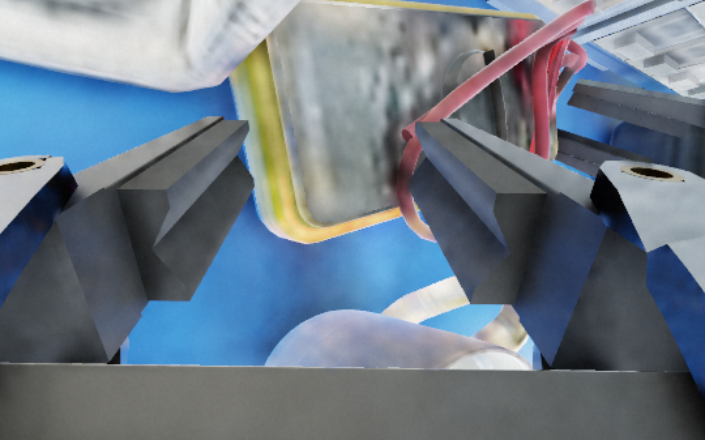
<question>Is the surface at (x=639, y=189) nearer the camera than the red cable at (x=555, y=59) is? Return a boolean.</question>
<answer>true</answer>
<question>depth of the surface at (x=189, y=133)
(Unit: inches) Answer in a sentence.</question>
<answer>From where the picture was taken, the surface at (x=189, y=133) is about 3.0 in away.</answer>
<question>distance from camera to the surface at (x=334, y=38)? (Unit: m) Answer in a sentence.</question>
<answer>In this image, the depth of the surface at (x=334, y=38) is roughly 0.115 m.</answer>
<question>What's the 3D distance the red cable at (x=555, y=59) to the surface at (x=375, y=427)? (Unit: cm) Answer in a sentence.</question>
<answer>Between the red cable at (x=555, y=59) and the surface at (x=375, y=427), the distance is 19.3 cm.</answer>
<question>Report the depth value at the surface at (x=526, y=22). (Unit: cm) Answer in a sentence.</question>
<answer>From the viewpoint of this photo, the surface at (x=526, y=22) is 17.5 cm away.</answer>
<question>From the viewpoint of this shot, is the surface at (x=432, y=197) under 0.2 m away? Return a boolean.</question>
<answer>true</answer>
